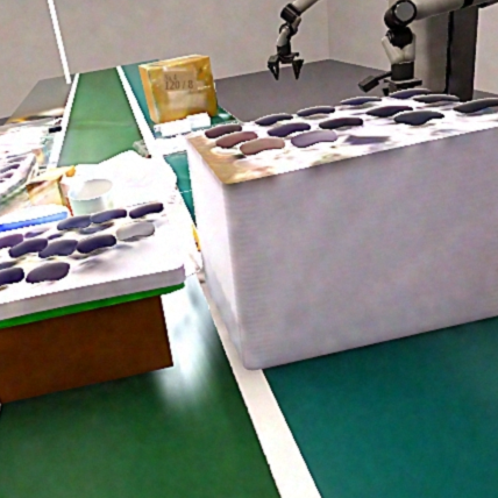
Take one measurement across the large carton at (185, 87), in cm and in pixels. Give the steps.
Physical span ≈ 35.7 cm
Opposite edges: (145, 95), (213, 83)
Span in pixels = √((213 − 145)² + (95 − 83)²) = 69 px
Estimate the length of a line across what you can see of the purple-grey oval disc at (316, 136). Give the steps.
Physical span ≈ 7.1 cm
Opposite edges: (290, 142), (336, 133)
Span in pixels = √((336 − 290)² + (142 − 133)²) = 47 px
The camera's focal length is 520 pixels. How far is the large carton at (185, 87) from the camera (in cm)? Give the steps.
Depth = focal length × physical span ÷ span in pixels = 520 × 35.7 ÷ 69 = 269.0 cm
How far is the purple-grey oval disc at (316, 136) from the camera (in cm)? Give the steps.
Depth = focal length × physical span ÷ span in pixels = 520 × 7.1 ÷ 47 = 78.6 cm
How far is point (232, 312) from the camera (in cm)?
87.3
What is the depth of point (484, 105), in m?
0.830
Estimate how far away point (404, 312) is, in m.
0.863
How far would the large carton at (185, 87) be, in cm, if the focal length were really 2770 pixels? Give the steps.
Depth = focal length × physical span ÷ span in pixels = 2770 × 35.7 ÷ 69 = 1433.2 cm
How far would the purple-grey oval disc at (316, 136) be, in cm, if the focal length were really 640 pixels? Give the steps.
Depth = focal length × physical span ÷ span in pixels = 640 × 7.1 ÷ 47 = 96.7 cm
